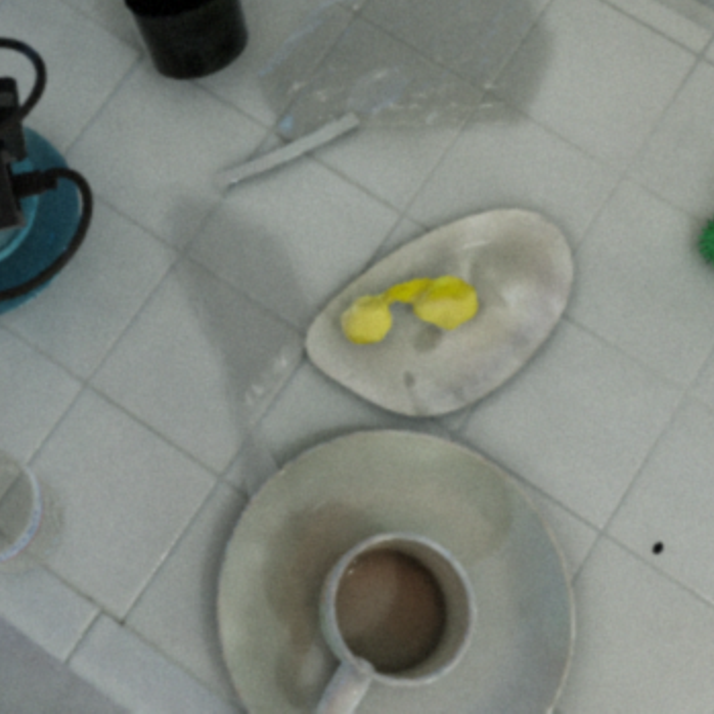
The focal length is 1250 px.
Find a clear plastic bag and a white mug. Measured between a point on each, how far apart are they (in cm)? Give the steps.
Clear plastic bag: at (442, 66), depth ≈ 89.5 cm
White mug: at (406, 631), depth ≈ 78.2 cm
Gap across the image ≈ 37.5 cm
Depth gap = 89.5 − 78.2 = 11.3 cm
Distance = √(gap across the image² + depth gap²) = √(37.5² + 11.3²) = 39.2 cm
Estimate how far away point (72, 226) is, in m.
0.838
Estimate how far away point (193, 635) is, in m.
0.798
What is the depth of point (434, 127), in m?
0.892
